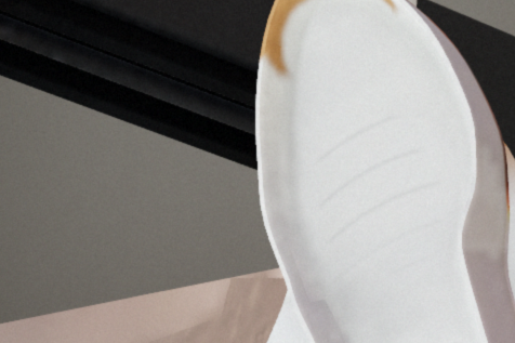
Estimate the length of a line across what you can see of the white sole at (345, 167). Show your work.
Real size ≈ 9.9 cm
Edge pixels: (258, 178), (505, 148)
Size in the image = √((505 − 258)² + (178 − 148)²) = 249 px
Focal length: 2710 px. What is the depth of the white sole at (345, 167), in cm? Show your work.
Depth = focal length × real size ÷ size in the image = 2710 × 9.9 ÷ 249 = 107.7 cm
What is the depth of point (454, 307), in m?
0.98
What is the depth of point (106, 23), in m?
1.61
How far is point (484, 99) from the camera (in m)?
1.03
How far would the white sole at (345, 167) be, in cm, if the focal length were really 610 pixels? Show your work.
Depth = focal length × real size ÷ size in the image = 610 × 9.9 ÷ 249 = 24.3 cm
